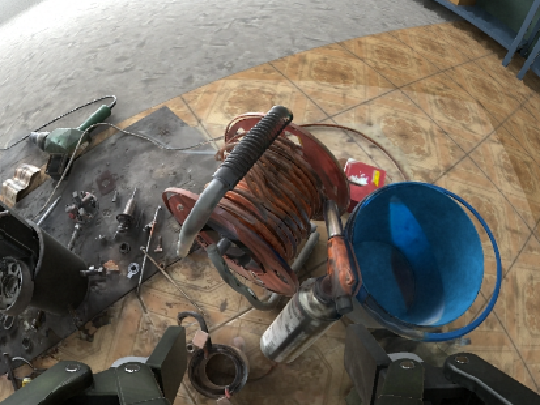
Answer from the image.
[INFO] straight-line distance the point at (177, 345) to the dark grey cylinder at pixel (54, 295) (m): 0.45
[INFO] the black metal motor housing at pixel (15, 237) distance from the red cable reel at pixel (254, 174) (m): 0.37
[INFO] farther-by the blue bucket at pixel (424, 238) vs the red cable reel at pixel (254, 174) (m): 0.12
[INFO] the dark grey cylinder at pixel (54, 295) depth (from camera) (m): 0.39
